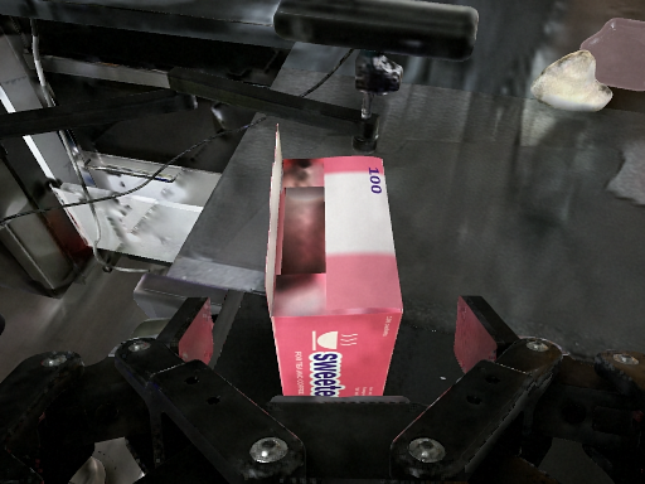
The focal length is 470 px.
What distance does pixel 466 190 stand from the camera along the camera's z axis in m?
0.518

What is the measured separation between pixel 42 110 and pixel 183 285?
0.282 m

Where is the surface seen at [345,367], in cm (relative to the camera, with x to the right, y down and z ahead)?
(1.4, 7.6, 28.4)

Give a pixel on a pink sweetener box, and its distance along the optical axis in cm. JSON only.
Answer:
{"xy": [344, 323], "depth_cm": 24.4}

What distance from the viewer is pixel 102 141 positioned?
121.4 cm

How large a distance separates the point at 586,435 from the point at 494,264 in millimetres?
355

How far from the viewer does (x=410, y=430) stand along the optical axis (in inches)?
3.16

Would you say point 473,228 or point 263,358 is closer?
point 263,358

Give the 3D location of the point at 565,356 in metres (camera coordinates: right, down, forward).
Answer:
(0.065, 0.031, 0.126)

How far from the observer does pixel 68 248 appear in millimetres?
1432

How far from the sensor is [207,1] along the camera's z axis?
0.825m

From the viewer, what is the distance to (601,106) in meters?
0.595

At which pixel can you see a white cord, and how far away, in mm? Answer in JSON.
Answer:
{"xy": [32, 22], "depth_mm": 873}

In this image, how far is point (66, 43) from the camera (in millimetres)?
1008

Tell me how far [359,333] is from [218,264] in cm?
23.6

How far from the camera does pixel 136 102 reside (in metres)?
0.540

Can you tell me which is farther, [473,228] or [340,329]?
[473,228]

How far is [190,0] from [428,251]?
659mm
